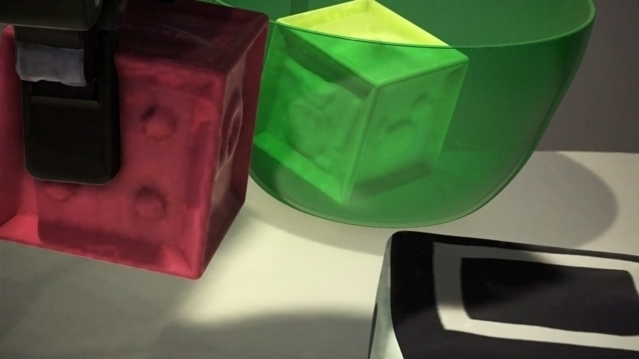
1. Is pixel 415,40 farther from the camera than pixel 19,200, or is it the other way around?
pixel 415,40
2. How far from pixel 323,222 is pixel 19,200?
0.25 m
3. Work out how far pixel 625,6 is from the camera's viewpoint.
1.28 m
